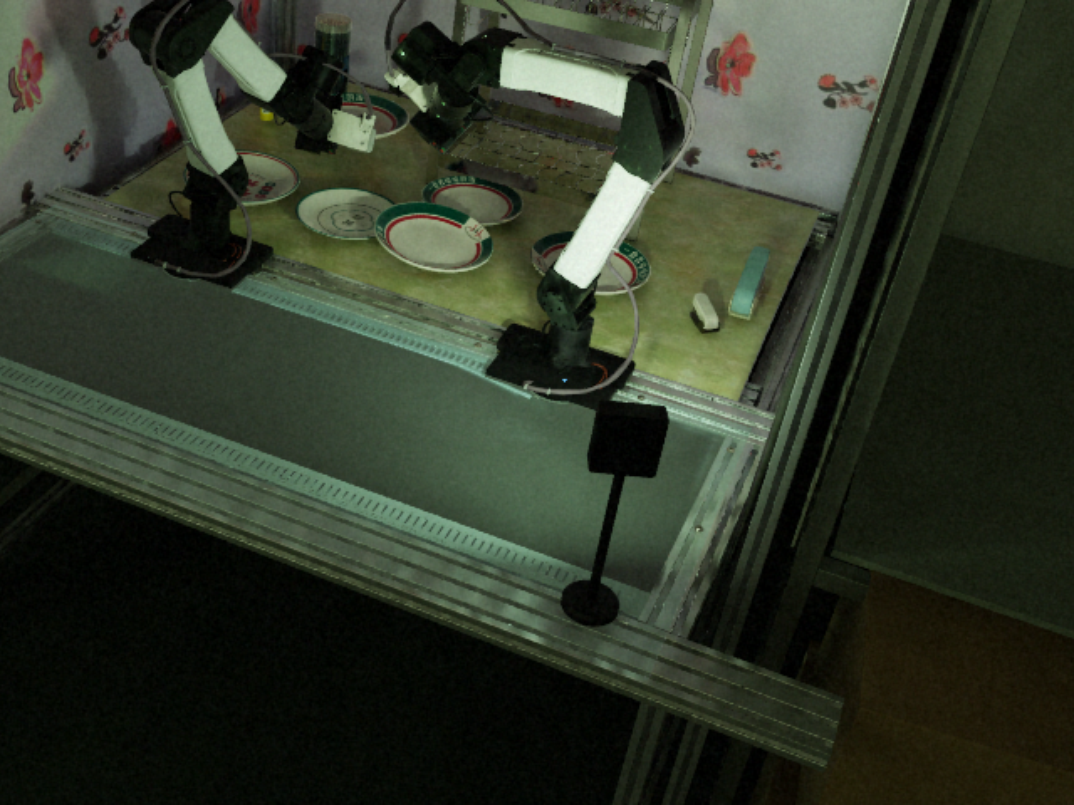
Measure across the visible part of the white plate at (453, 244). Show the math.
Actual size ≈ 19.8 cm
Edges: (374, 222), (491, 251)
Size in the image = √((491 - 374)² + (251 - 222)²) = 121 px
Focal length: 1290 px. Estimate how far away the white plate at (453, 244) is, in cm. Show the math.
Depth = focal length · actual size / size in the image = 1290 · 19.8 / 121 = 211.1 cm
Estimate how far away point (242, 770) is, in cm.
221.0
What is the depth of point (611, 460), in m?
1.366
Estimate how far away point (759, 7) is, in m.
2.322
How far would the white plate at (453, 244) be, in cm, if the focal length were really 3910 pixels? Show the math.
Depth = focal length · actual size / size in the image = 3910 · 19.8 / 121 = 639.8 cm
